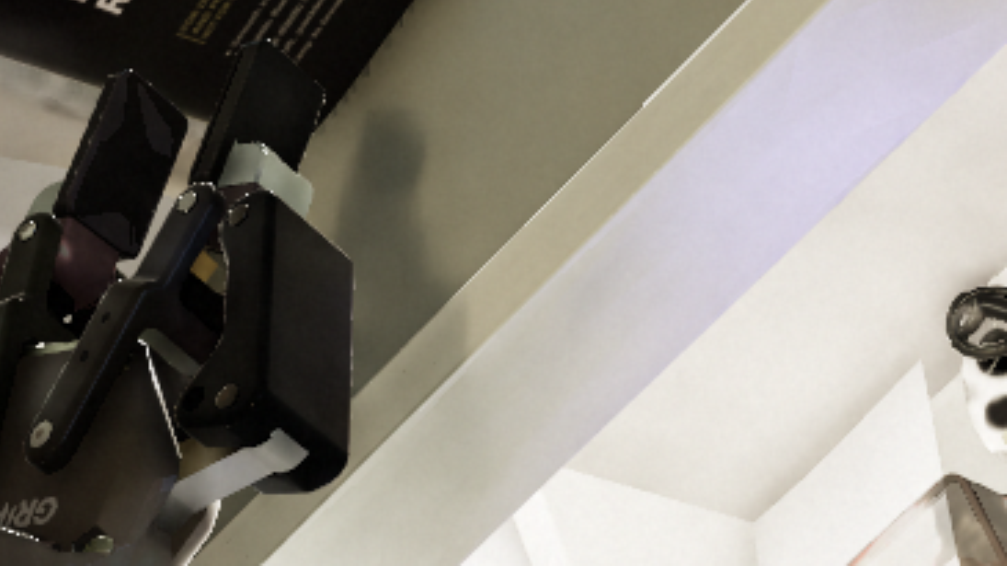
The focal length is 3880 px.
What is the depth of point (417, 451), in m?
0.998
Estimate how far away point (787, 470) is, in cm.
158.1
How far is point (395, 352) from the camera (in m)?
0.998
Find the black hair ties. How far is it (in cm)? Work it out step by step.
Pixel: (997, 305)
Edge pixels: (975, 289), (975, 358)
Apparent span = 358 - 289 = 69 px
Physical span ≈ 2.7 cm
Depth = focal length · physical span / apparent span = 3880 · 2.7 / 69 = 151.8 cm
